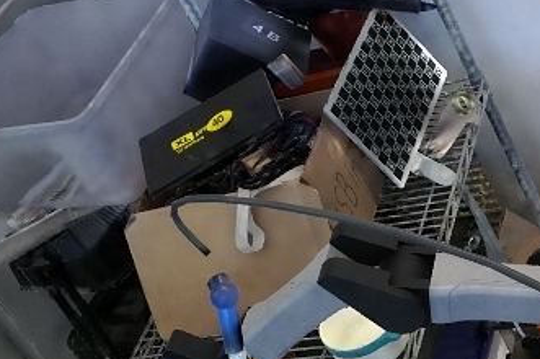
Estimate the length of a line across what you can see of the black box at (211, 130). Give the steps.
Actual span ≈ 25.4 cm
Endpoints: (143, 170), (273, 95)
Apparent span = √((273 − 143)² + (170 − 95)²) = 150 px
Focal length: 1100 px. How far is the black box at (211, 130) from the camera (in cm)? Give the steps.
Depth = focal length × actual span / apparent span = 1100 × 25.4 / 150 = 186.3 cm
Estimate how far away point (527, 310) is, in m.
1.206
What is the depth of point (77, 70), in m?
2.473
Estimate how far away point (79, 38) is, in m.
2.420
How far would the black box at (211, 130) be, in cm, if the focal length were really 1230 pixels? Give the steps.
Depth = focal length × actual span / apparent span = 1230 × 25.4 / 150 = 208.3 cm
